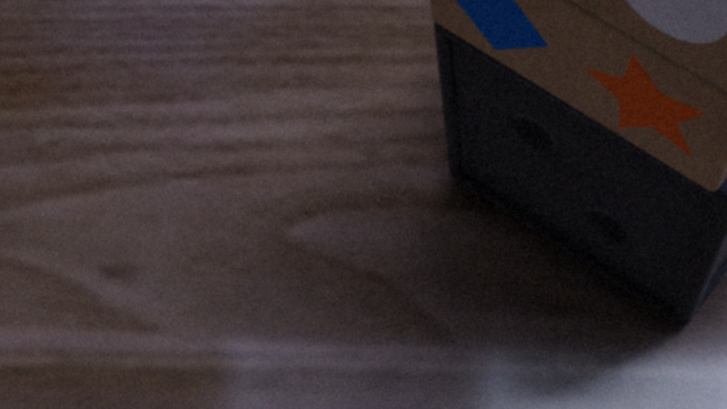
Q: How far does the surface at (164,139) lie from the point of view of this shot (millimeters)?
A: That's 235 mm.
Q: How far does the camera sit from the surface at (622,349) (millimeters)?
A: That's 205 mm.
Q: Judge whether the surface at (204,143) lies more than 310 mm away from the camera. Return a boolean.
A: False
